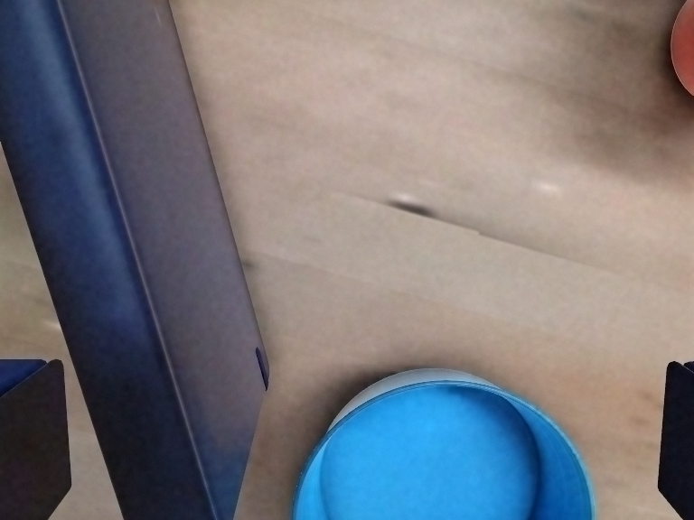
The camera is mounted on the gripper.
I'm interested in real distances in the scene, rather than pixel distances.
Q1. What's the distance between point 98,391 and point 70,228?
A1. Approx. 1.5 inches

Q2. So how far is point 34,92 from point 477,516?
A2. Approx. 10.2 inches

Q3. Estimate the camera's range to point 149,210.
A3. Approx. 7.6 inches

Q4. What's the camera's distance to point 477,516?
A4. Approx. 13.0 inches

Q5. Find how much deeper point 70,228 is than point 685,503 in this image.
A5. Approx. 2.8 inches

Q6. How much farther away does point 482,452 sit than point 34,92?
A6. Approx. 6.5 inches

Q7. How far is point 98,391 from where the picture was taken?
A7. Approx. 6.7 inches

